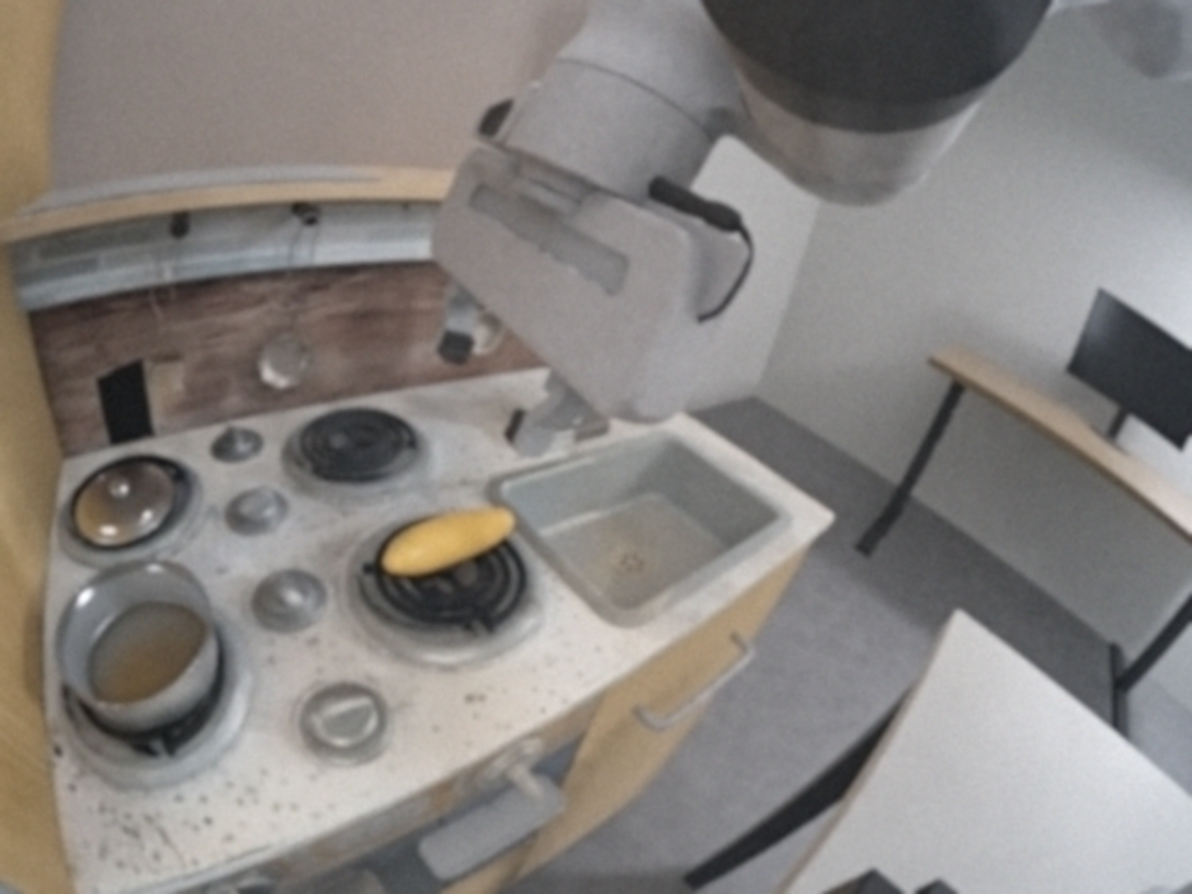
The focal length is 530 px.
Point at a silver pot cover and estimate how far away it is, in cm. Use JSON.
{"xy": [112, 514], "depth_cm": 25.1}
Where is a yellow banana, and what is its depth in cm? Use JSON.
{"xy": [406, 557], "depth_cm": 28.1}
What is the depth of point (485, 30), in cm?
46.0
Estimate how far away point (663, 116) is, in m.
0.184
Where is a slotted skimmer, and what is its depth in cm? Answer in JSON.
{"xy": [276, 358], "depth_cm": 39.0}
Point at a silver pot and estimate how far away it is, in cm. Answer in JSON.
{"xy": [157, 632], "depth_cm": 20.4}
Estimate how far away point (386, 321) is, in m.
0.467
